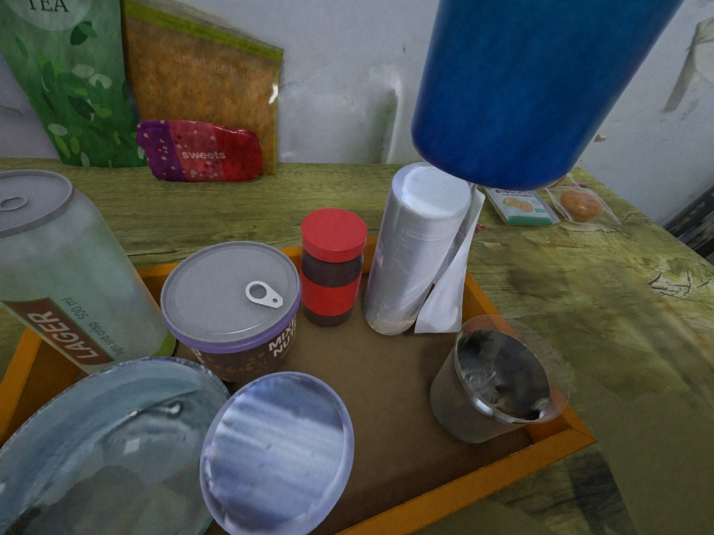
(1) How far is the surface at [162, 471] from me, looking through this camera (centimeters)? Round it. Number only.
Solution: 20
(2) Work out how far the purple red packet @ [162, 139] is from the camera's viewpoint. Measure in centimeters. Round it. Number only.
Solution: 39
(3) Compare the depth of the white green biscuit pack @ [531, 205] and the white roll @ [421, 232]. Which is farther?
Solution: white green biscuit pack
